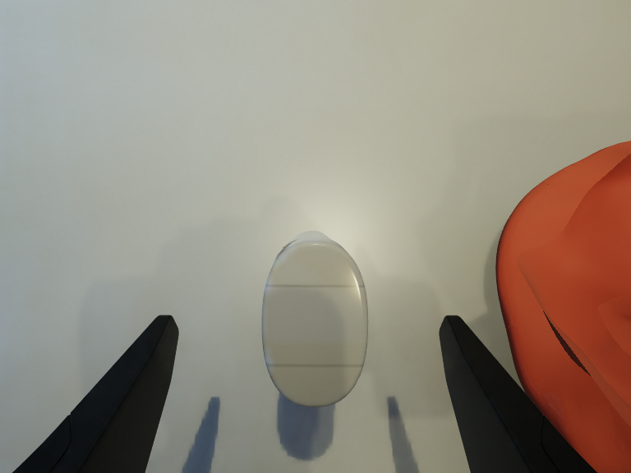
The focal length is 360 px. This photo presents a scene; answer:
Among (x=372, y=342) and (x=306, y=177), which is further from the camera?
(x=306, y=177)

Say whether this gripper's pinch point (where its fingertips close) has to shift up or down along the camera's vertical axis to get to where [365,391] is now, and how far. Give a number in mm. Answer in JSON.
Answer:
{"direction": "down", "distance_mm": 57}

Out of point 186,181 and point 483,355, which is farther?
point 186,181

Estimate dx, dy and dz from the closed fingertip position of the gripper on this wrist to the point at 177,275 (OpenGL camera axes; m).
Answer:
(-0.082, 0.005, -0.102)

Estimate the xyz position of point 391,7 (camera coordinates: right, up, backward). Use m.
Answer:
(0.060, 0.182, -0.287)

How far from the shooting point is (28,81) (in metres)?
0.265

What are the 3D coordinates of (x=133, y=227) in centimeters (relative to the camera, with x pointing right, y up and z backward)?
(-11.5, 0.5, -22.9)

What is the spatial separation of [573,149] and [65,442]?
30.4 cm

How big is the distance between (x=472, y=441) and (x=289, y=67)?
0.256 meters

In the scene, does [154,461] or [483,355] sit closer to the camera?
[483,355]

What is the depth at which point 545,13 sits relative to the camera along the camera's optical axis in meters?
0.285

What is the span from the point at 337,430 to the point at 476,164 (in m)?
0.187

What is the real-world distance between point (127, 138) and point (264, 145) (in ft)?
0.312

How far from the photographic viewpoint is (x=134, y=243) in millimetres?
226

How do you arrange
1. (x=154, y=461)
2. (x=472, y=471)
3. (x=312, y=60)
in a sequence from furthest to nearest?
(x=312, y=60), (x=154, y=461), (x=472, y=471)

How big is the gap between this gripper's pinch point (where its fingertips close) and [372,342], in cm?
10.1

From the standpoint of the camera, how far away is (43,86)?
26.3cm

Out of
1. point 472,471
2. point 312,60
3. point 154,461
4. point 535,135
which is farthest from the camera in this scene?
point 312,60

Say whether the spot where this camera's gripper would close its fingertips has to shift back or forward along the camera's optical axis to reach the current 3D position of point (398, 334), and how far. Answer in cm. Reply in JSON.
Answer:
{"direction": "forward", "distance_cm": 9.1}

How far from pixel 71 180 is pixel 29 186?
27 millimetres

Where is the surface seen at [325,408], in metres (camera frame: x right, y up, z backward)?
(0.006, -0.093, -0.196)

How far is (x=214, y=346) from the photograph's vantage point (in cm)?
20.6

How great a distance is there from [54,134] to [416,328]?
273 millimetres

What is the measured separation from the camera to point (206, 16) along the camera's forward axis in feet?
0.933

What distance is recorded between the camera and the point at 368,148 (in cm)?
24.7

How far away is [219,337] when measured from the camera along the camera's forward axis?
0.682 ft

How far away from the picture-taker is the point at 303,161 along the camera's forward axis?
24.4 centimetres
